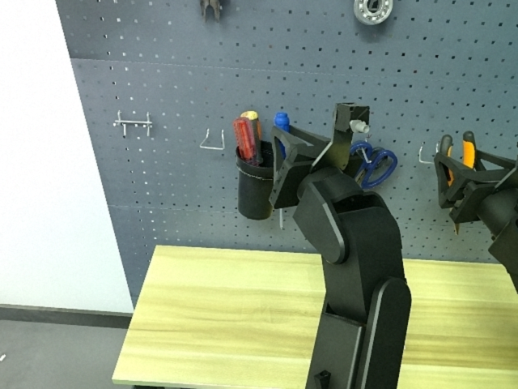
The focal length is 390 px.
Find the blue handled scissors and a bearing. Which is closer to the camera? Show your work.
Blue handled scissors: pixel (380, 180), depth ≈ 66.5 cm
Bearing: pixel (358, 6), depth ≈ 50.6 cm
Depths: 50.6 < 66.5
Closer: bearing
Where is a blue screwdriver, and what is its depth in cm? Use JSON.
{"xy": [282, 121], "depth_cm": 48.7}
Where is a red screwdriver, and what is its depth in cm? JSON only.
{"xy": [248, 155], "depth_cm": 59.9}
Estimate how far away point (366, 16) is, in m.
0.51
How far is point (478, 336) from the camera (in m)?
0.69
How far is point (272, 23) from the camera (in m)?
0.55
